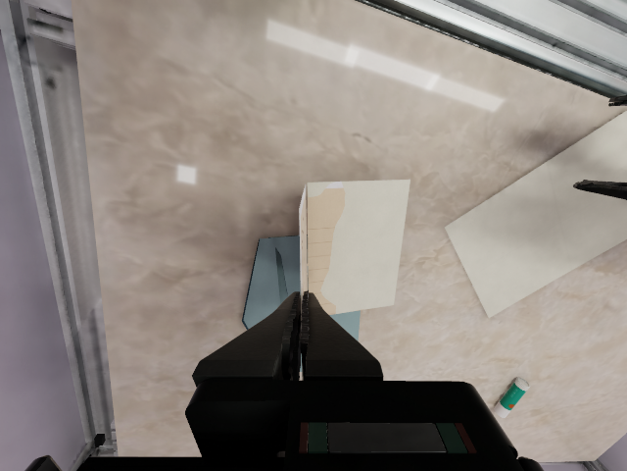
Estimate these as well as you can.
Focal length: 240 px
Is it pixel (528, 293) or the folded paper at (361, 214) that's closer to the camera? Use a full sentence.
Of pixel (528, 293) and the folded paper at (361, 214), the lower depth value goes to the folded paper at (361, 214).

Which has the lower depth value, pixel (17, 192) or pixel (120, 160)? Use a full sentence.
Comparing pixel (17, 192) and pixel (120, 160), the smaller distance from the camera belongs to pixel (120, 160).

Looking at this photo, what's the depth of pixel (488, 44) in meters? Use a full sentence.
From the lens, pixel (488, 44) is about 0.223 m away.

